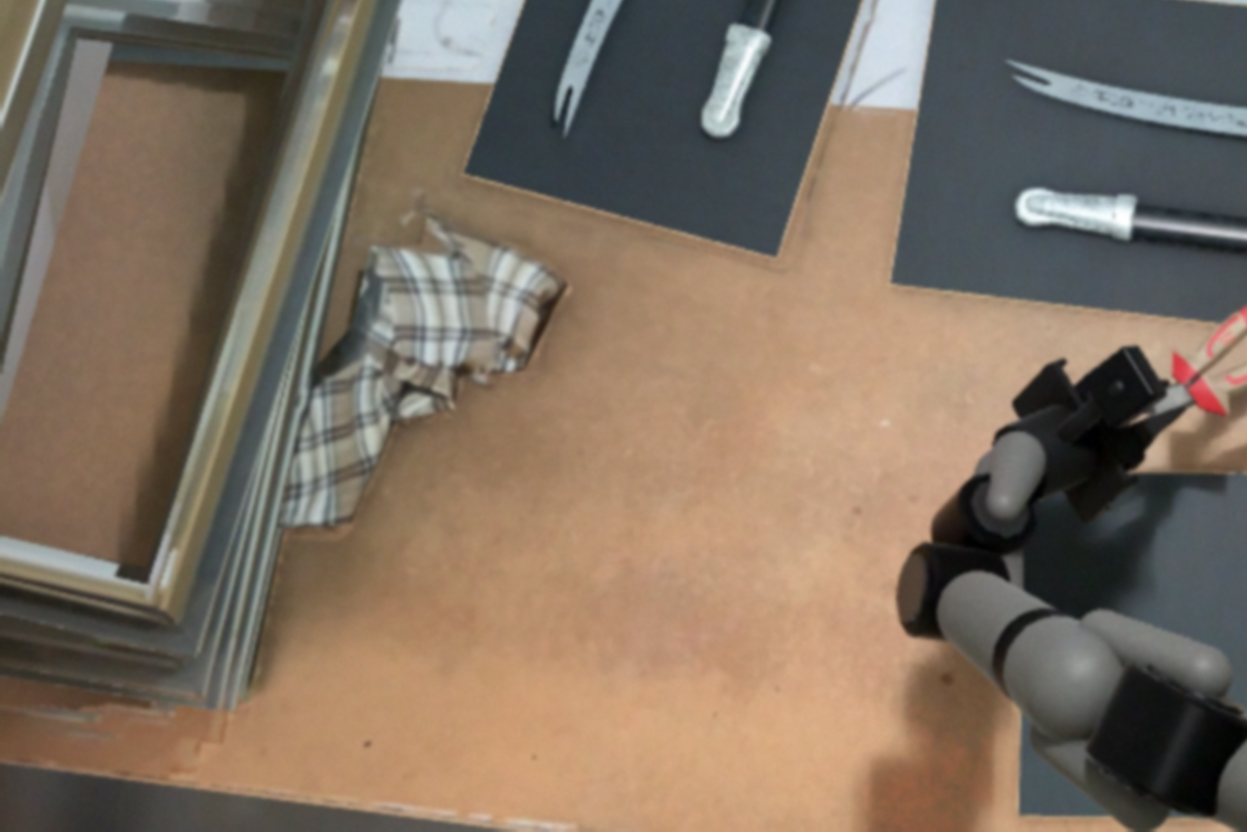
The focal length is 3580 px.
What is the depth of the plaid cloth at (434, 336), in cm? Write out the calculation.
True size: about 24.5 cm
Opposite edges: (340, 525), (485, 234)
Apparent size = sqrt((485 - 340)^2 + (525 - 234)^2) = 325 px
Depth = focal length * true size / apparent size = 3580 * 24.5 / 325 = 269.9 cm
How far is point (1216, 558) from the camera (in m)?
2.611
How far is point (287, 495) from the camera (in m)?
2.671
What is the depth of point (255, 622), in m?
2.629
